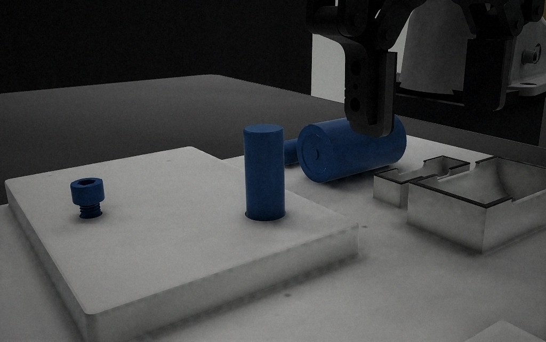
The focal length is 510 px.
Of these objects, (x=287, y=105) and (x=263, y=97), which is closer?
(x=287, y=105)

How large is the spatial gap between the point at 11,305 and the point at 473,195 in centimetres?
20.3

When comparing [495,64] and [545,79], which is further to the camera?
[545,79]

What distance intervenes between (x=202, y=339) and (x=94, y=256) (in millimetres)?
51

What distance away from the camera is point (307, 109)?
1.717 feet

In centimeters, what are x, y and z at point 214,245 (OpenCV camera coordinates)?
(-2.1, 2.7, 18.4)

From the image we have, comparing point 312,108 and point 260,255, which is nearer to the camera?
point 260,255

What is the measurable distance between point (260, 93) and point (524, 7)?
0.386 meters

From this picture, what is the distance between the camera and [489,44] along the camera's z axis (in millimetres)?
269

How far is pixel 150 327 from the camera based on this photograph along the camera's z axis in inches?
6.14

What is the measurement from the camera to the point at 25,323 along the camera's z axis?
165 mm

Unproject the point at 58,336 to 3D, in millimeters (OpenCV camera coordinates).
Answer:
(-66, 51, 158)

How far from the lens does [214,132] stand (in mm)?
438

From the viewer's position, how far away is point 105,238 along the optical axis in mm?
191

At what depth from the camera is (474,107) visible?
284 mm

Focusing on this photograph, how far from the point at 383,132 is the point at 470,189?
0.058 m

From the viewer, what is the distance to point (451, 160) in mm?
282
